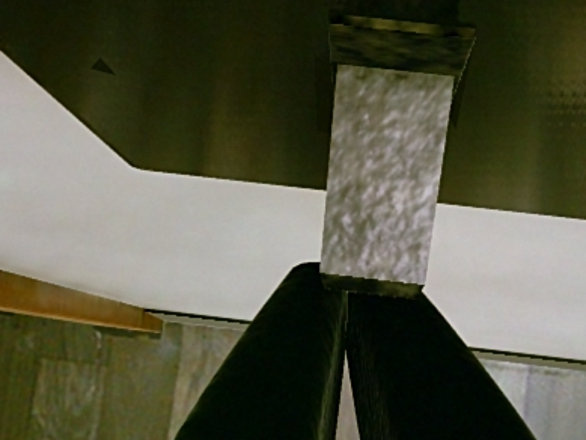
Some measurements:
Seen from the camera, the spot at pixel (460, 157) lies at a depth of 3.8 inches.
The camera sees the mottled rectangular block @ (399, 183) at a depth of 2.7 inches.
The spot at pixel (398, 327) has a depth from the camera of 3.1 inches.
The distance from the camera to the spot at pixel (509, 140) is 3.5 inches.
